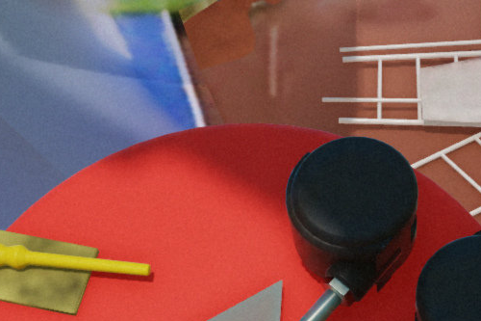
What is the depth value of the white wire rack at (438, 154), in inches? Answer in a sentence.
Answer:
The scene depth at the white wire rack at (438, 154) is 37.1 in.
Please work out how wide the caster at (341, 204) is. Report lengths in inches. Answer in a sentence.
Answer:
Side to side, the width of the caster at (341, 204) is about 2.0 in.
